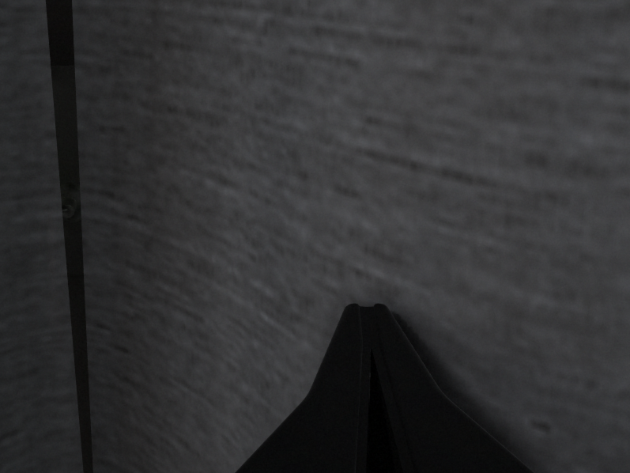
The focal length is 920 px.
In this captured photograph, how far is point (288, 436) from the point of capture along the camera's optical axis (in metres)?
0.09

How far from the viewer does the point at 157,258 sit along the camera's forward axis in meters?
0.19

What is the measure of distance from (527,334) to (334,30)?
0.05 metres

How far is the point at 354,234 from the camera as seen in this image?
0.14m

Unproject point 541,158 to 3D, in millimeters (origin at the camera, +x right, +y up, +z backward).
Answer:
(27, 9, -110)

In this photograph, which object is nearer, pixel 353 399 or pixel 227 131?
pixel 353 399

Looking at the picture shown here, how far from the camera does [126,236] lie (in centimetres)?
19.4

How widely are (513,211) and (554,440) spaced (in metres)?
0.03

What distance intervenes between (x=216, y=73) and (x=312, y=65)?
0.101 ft

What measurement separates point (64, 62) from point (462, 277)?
5.319ft

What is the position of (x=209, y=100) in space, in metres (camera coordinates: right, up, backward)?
(-0.019, 0.024, -0.165)

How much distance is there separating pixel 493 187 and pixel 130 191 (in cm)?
9.7

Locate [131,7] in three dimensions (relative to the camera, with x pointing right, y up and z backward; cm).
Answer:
(-3.6, 4.5, -18.0)

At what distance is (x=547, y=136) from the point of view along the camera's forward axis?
0.11 m

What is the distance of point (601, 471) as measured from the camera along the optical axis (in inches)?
4.52

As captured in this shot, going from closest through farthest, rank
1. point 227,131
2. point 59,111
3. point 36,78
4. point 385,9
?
point 385,9 → point 227,131 → point 36,78 → point 59,111

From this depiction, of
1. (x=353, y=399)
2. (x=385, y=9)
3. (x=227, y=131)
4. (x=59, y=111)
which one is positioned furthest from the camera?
(x=59, y=111)

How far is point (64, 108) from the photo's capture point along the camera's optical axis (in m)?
1.67

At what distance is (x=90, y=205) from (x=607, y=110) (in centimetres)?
12.4

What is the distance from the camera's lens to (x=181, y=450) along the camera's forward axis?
0.19 metres

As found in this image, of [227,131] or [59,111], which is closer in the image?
[227,131]

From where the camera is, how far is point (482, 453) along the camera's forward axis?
0.09 meters

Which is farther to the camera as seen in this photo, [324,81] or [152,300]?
[152,300]
